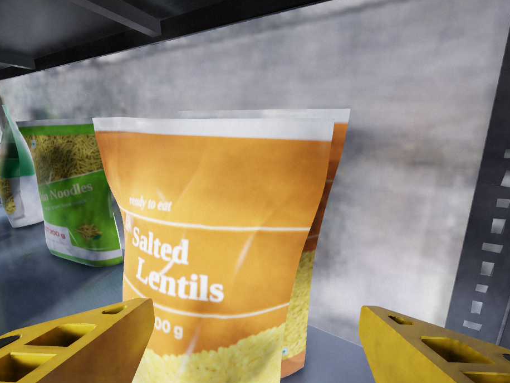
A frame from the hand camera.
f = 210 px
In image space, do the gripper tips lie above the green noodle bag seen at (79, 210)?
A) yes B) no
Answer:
B) no
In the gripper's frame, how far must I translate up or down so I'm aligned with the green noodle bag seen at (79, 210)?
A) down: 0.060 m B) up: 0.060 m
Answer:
A) down: 0.060 m
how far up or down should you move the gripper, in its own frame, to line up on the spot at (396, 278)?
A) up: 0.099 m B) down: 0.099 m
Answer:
B) down: 0.099 m
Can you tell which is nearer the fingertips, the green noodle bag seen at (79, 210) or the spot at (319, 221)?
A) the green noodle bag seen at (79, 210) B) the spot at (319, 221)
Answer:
B) the spot at (319, 221)
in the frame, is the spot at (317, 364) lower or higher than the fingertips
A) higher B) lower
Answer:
B) lower
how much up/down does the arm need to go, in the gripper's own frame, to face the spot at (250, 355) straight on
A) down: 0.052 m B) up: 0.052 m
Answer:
A) down: 0.052 m
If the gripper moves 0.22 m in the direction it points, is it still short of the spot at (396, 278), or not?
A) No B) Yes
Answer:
A) No
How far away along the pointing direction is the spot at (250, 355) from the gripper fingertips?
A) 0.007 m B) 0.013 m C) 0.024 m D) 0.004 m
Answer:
C) 0.024 m
